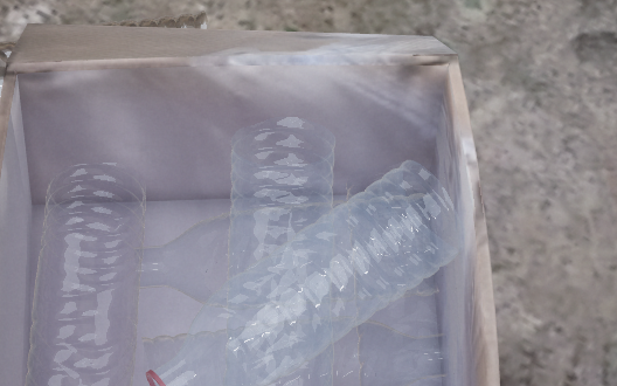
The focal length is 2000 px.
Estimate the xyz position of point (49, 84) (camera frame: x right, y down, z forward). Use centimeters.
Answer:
(-14.9, -6.2, 115.0)

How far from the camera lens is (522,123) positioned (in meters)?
1.324

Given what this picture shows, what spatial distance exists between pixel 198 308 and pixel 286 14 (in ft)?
0.737

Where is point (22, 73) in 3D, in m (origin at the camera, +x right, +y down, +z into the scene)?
(-0.163, -0.068, 1.136)

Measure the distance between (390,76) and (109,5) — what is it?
28.1 centimetres

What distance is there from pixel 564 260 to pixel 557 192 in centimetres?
4.7

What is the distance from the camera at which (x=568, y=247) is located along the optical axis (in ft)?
4.230

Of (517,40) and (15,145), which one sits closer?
(15,145)

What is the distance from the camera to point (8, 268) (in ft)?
3.771

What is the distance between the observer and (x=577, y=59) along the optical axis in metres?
1.347

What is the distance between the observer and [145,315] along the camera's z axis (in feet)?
4.123

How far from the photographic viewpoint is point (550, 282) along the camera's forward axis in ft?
4.196

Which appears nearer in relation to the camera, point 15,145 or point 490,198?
point 15,145

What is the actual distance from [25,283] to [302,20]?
0.276 m

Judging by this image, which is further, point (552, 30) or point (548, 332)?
point (552, 30)

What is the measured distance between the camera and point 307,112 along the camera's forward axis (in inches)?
46.99

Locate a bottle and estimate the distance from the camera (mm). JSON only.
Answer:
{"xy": [101, 325], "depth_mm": 1166}

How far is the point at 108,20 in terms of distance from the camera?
1.354 m
